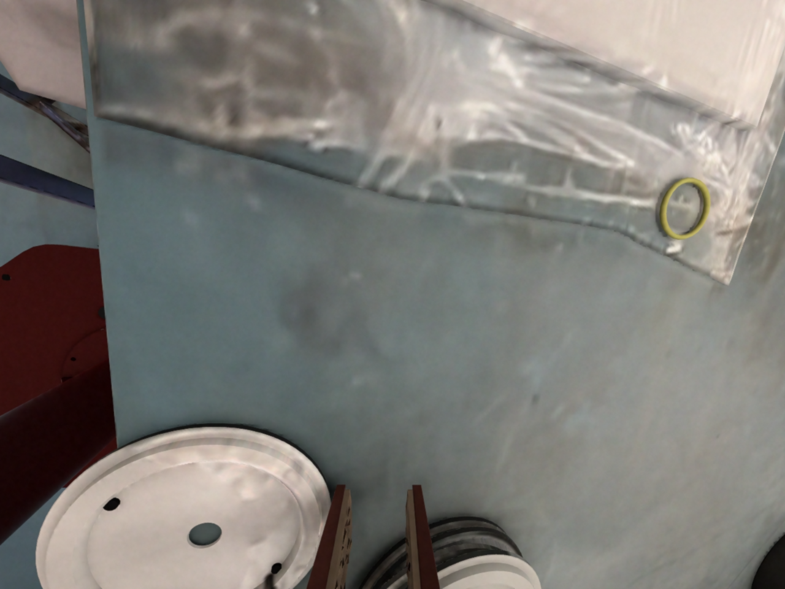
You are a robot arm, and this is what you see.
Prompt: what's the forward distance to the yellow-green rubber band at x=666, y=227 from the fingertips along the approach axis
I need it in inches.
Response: About 1.8 in

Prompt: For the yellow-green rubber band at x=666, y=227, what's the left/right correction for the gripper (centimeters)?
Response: Right: 14.0 cm

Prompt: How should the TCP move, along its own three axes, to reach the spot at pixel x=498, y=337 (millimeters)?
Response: Right: 54 mm, up: 63 mm, forward: 28 mm

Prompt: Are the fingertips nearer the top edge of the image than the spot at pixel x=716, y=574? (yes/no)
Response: Yes

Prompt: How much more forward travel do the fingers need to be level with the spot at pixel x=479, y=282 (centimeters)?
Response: About 2.5 cm

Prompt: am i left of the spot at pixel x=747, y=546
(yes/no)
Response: Yes

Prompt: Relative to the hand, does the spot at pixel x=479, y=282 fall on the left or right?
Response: Right

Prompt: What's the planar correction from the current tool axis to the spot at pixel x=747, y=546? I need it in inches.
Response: Right: 12.8 in, down: 6.4 in

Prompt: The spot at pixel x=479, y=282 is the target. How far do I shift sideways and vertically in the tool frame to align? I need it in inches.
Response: Right: 1.7 in, up: 3.5 in

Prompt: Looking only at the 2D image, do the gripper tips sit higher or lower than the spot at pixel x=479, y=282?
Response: Lower

